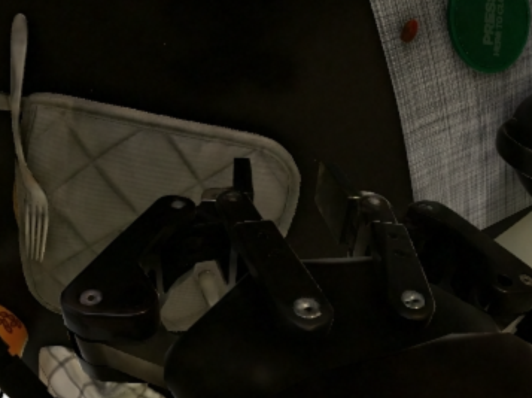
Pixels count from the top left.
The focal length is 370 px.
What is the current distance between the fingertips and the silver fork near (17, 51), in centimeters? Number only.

19.0

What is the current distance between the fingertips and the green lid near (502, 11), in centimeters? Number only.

22.4

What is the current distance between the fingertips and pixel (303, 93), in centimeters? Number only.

9.7

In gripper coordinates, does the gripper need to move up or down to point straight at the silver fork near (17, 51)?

up

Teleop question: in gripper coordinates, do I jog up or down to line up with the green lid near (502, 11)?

up

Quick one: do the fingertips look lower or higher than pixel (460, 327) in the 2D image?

higher

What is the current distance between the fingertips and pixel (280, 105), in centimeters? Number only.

9.2

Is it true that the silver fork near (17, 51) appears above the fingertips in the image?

yes

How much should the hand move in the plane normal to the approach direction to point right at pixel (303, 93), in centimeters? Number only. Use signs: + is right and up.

[2.7, 2.2]

